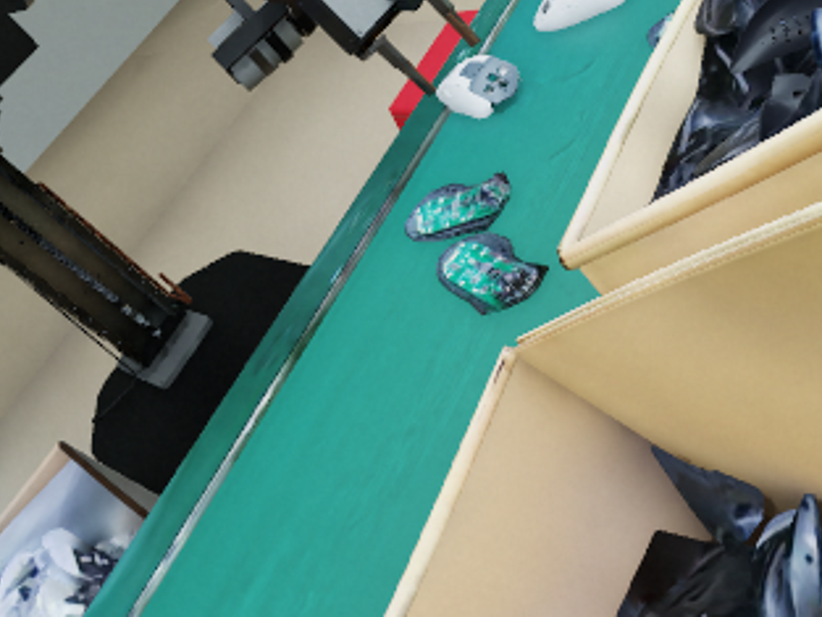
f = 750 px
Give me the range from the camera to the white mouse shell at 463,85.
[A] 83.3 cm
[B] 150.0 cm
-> A
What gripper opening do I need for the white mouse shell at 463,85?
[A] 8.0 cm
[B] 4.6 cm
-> A
